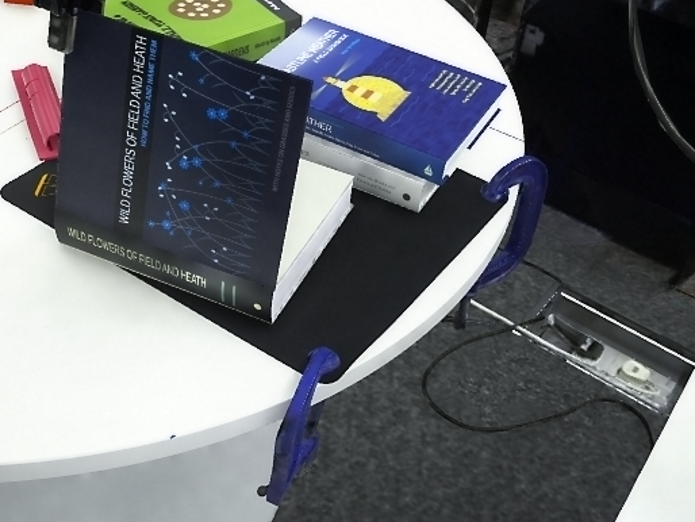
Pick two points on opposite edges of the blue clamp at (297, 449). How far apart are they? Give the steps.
True span: about 15.0 cm
Opposite edges: (278, 505), (332, 351)
Apparent span = sqrt((332 - 278)^2 + (505 - 351)^2) = 163 px
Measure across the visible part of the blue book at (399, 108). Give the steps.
True span: about 26.7 cm
Opposite edges: (261, 58), (479, 137)
Apparent span = sqrt((479 - 261)^2 + (137 - 58)^2) = 232 px
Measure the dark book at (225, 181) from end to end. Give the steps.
True span: about 30.2 cm
Opposite edges: (59, 129), (344, 218)
Apparent span = sqrt((344 - 59)^2 + (218 - 129)^2) = 299 px
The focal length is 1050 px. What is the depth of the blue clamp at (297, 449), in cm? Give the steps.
Depth = focal length * true span / apparent span = 1050 * 15.0 / 163 = 96.6 cm
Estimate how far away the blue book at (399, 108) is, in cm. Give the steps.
Depth = focal length * true span / apparent span = 1050 * 26.7 / 232 = 120.8 cm
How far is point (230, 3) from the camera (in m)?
1.380
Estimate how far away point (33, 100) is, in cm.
120.3
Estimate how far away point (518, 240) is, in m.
1.255
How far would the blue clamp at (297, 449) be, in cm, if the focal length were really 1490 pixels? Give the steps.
Depth = focal length * true span / apparent span = 1490 * 15.0 / 163 = 137.1 cm
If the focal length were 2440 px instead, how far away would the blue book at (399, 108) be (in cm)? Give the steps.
Depth = focal length * true span / apparent span = 2440 * 26.7 / 232 = 280.8 cm
